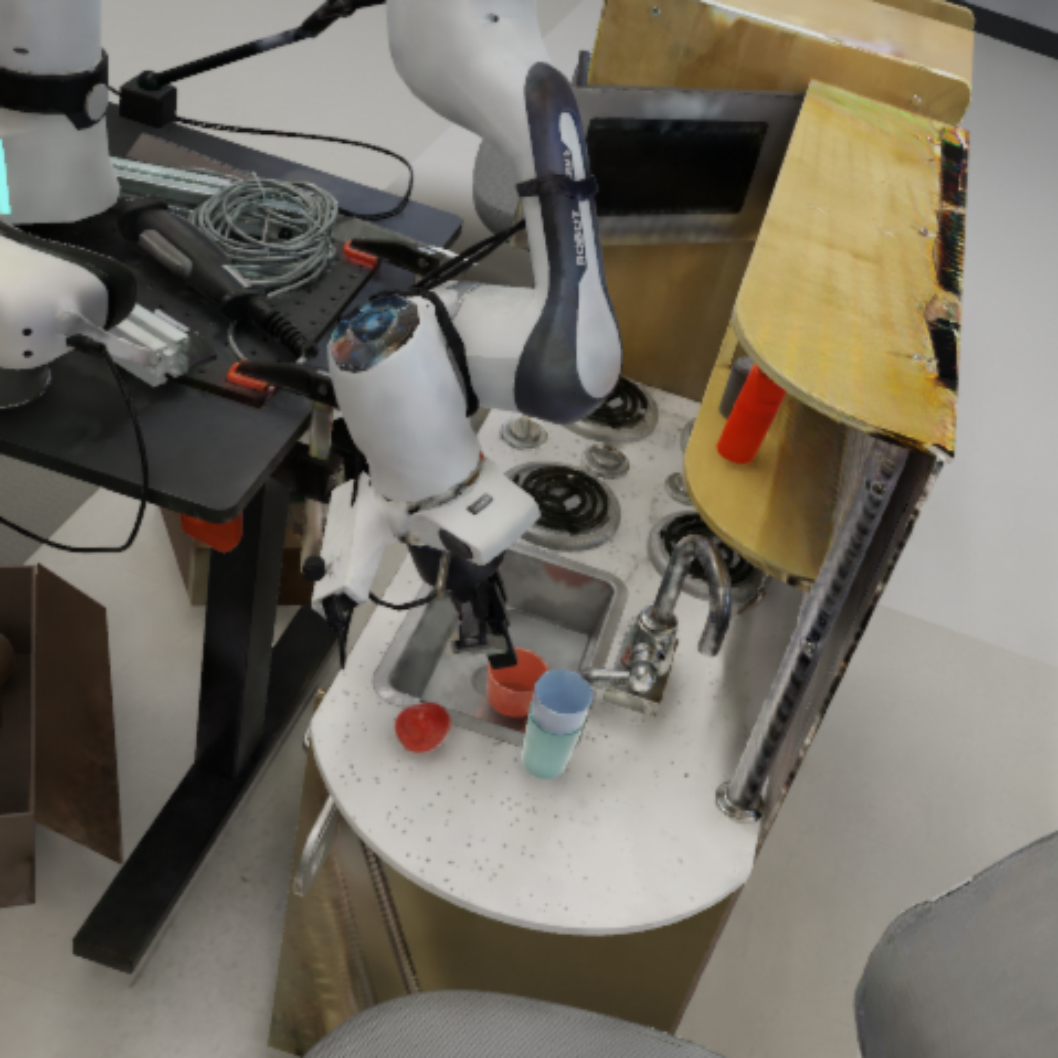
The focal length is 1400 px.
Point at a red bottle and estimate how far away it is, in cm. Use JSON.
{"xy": [758, 398], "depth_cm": 113.4}
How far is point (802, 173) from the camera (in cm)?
124.9
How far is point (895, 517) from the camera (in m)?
1.025
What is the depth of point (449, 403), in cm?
101.3
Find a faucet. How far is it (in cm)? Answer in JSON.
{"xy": [661, 610], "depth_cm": 123.6}
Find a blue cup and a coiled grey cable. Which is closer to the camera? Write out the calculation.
Blue cup: at (566, 707), depth ≈ 116.7 cm
Coiled grey cable: at (257, 252), depth ≈ 136.2 cm
Compare the depths: 116.7 < 136.2
Closer: blue cup
